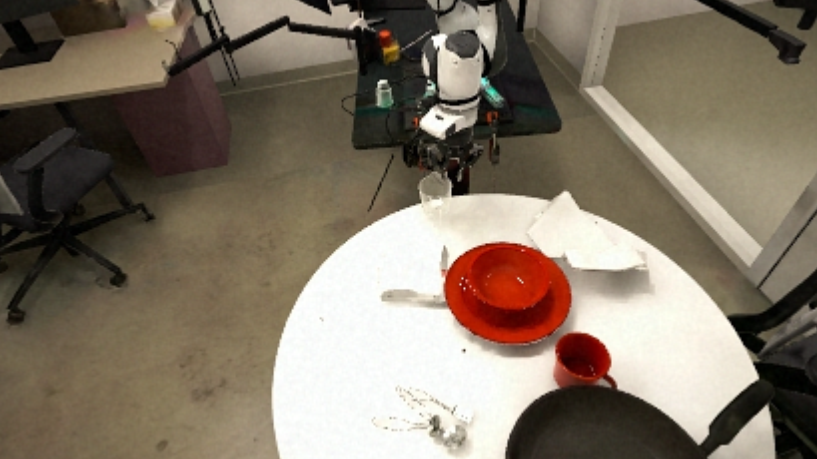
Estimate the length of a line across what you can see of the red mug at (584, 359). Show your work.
Physical size ≈ 9.3 cm
Opposite edges: (584, 385), (586, 333)
Size in the image = √((586 − 584)² + (385 − 333)²) = 52 px
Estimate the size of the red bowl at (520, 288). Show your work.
Physical size ≈ 16.6 cm
Opposite edges: (467, 279), (549, 279)
Size in the image = 549 − 467 = 82 px
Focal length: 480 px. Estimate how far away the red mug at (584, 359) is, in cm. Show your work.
Distance = focal length × physical size ÷ size in the image = 480 × 9.3 ÷ 52 = 85.8 cm
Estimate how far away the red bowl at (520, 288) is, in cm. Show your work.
Distance = focal length × physical size ÷ size in the image = 480 × 16.6 ÷ 82 = 97.2 cm
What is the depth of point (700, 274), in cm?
189.6
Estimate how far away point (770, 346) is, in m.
1.04
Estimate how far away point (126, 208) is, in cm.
233.1
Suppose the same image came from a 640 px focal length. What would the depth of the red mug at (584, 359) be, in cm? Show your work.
Distance = focal length × physical size ÷ size in the image = 640 × 9.3 ÷ 52 = 114.5 cm
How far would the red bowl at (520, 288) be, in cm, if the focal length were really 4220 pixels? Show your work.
Distance = focal length × physical size ÷ size in the image = 4220 × 16.6 ÷ 82 = 854.3 cm
